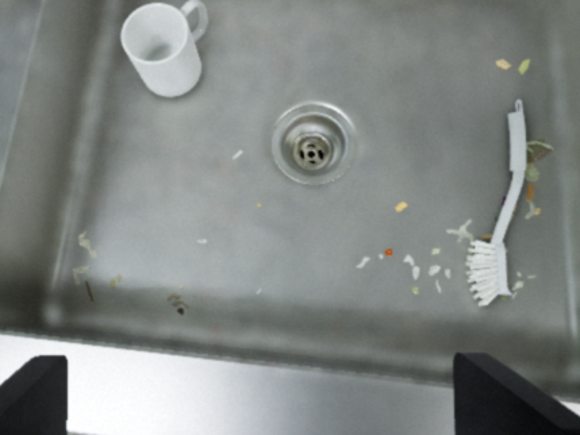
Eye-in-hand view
Input: In this wrist-cam shot, is the spot at (287, 427) right of the fingers? Reply YES or NO.
Output: YES.
Input: Along the direction of approach, how far does the spot at (342, 431) lie ahead of the tips? Use centimeters. Roughly is fine. Number only.
Output: 33
Input: Hey, is the spot at (183, 370) within 30 centimetres of your fingertips right now? Reply YES or NO.
Output: NO.
